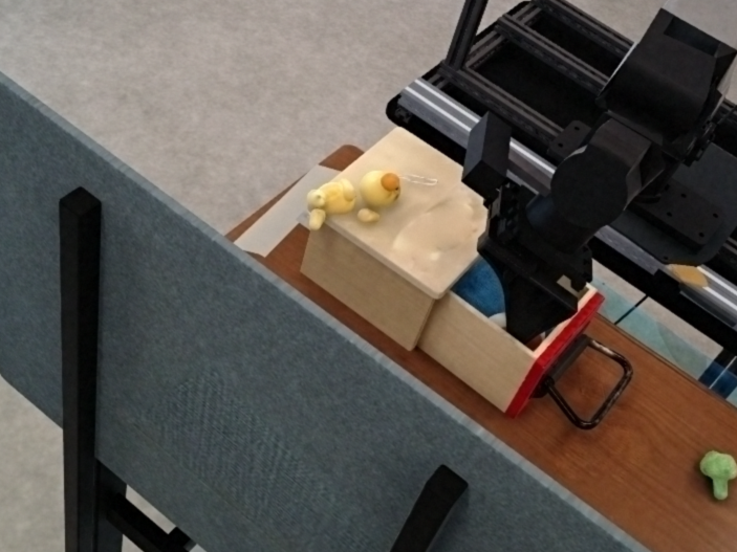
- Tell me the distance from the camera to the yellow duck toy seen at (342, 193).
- roughly 923 mm
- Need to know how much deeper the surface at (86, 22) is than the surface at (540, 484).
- roughly 1592 mm
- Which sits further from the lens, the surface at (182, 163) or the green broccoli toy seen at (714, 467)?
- the surface at (182, 163)
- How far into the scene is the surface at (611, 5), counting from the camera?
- roughly 2645 mm
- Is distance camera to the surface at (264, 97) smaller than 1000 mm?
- no
